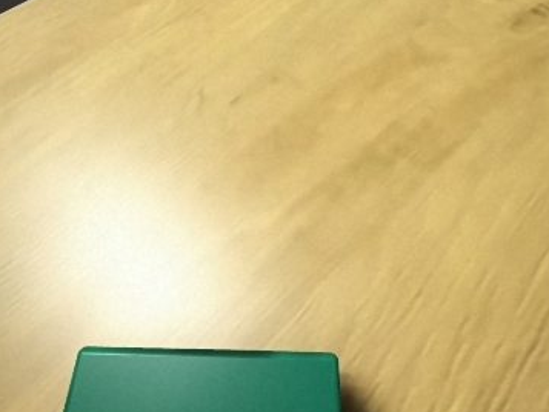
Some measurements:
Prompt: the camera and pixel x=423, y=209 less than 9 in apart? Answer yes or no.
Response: Yes.

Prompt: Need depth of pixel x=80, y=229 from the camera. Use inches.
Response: It's 5 in away.

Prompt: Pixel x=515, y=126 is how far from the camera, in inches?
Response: 6 in from the camera.

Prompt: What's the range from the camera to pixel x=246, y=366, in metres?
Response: Depth: 0.07 m.

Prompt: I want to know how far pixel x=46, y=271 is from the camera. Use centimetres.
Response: I'd estimate 13 cm.

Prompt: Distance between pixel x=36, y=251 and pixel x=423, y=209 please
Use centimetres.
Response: About 14 cm apart.

